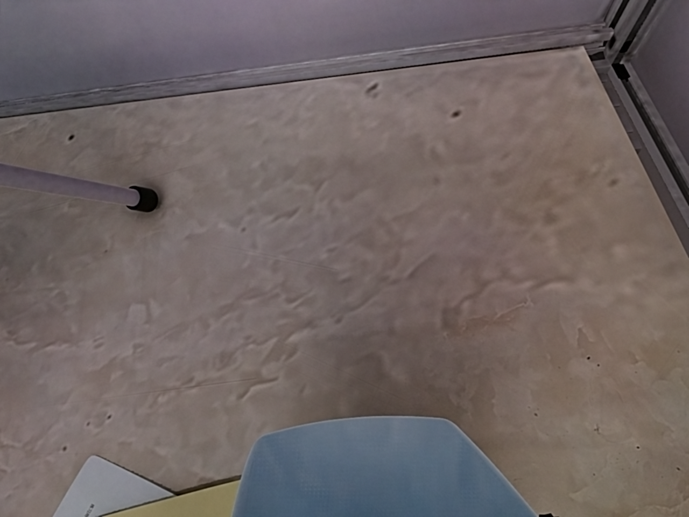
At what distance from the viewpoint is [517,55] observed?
1.450 ft

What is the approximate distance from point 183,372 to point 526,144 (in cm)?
31.5

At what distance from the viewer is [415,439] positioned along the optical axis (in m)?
0.157

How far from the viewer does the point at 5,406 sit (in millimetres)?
319

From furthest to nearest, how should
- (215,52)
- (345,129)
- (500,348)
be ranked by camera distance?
(215,52), (345,129), (500,348)

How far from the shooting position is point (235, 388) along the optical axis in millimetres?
319

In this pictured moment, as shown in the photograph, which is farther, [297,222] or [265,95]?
[265,95]

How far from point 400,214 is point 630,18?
0.966 ft

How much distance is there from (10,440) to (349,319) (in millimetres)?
229

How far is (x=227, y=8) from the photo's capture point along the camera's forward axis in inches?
16.26

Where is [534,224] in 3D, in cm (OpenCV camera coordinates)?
(14.2, -2.6, 36.5)

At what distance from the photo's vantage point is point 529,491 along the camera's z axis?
287mm

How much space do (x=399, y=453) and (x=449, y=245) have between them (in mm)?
240

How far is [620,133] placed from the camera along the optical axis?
0.399m

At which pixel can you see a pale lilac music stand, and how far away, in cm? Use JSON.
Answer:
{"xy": [114, 193], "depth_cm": 33.9}

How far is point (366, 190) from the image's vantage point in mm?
383

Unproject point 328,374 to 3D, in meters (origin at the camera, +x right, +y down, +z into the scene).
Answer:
(-0.010, 0.076, 0.321)

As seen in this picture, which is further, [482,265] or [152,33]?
[152,33]
